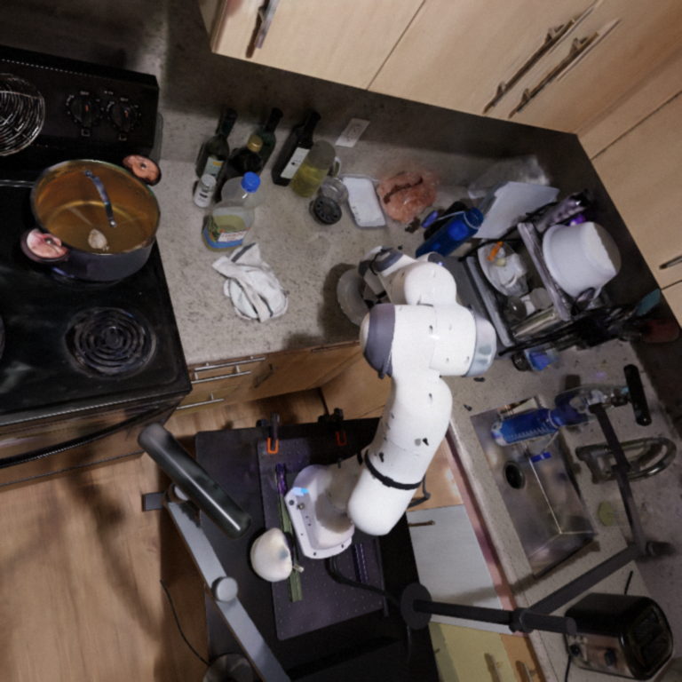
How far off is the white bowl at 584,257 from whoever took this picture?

1.41 m or so.

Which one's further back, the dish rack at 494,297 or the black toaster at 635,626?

I'd go with the dish rack.

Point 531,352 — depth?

The camera is 1.66 m from point 531,352.

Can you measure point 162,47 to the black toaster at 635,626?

Best guess: 1.87 m.

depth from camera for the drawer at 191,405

Maybe 1.58 m.

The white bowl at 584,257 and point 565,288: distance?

I get 0.11 m.

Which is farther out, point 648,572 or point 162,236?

My answer is point 648,572.

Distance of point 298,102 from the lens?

It's about 1.27 m away.

